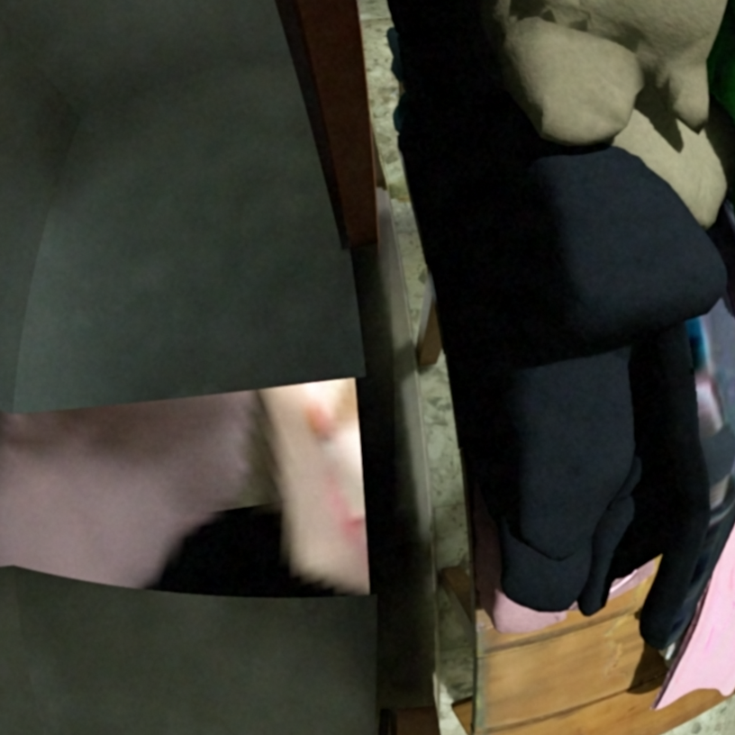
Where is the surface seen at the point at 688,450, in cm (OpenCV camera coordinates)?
(13.4, 3.5, 13.8)

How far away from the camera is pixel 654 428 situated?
0.564 ft

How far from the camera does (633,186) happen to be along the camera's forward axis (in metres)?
0.111

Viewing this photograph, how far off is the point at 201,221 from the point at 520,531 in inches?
52.87

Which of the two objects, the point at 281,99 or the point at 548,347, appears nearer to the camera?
the point at 548,347

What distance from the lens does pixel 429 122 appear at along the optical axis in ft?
0.950

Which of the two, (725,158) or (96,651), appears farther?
(96,651)

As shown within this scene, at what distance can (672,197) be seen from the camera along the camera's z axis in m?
0.107

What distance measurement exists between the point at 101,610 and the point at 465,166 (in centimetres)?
139.0

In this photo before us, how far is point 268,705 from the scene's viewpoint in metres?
0.855

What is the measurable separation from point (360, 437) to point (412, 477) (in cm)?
16.7

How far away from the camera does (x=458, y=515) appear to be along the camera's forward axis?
109.2cm

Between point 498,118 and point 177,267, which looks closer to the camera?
point 498,118

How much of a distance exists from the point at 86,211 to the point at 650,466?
182.2cm

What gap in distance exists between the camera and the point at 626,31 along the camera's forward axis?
0.088 meters

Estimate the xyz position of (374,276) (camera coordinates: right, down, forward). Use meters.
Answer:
(0.021, -0.253, 1.150)

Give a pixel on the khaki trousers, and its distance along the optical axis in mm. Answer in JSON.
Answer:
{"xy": [622, 38], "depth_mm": 92}

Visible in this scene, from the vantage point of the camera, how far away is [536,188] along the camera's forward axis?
137 mm
